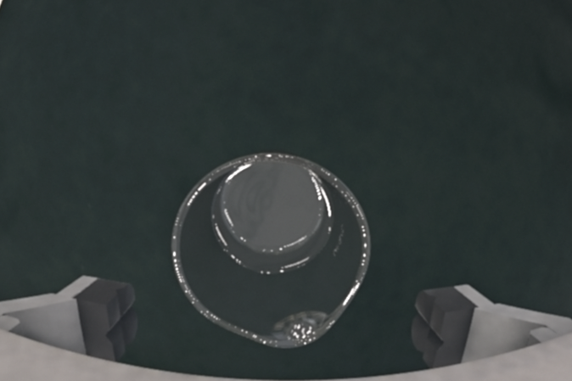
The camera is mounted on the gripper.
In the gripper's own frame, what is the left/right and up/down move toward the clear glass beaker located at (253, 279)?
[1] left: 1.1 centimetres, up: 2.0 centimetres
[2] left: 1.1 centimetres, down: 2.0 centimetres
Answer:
[2]
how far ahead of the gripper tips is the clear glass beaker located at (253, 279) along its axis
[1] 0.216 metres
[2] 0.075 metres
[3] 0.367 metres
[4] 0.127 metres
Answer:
[2]
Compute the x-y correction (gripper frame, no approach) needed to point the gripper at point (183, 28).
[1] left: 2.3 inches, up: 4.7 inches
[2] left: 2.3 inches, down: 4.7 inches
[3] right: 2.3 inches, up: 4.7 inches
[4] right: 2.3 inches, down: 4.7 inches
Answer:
[1]
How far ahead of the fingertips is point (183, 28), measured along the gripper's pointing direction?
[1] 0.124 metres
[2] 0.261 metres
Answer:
[1]
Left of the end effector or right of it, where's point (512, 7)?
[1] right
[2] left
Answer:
[1]
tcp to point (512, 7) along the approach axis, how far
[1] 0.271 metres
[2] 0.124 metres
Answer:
[2]
